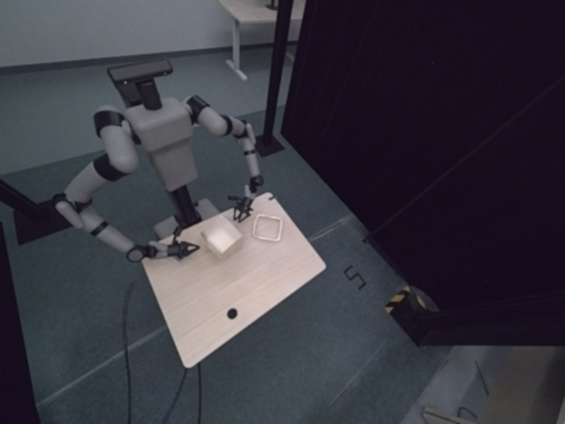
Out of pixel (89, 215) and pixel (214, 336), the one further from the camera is pixel (214, 336).
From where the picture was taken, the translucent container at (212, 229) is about 103 cm away.
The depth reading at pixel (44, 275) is 146 cm.
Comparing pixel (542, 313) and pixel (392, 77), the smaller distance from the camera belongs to pixel (542, 313).
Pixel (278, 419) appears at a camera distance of 128 cm.
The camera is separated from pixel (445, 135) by 129 cm.
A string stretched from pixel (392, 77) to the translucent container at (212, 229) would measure 149 cm.
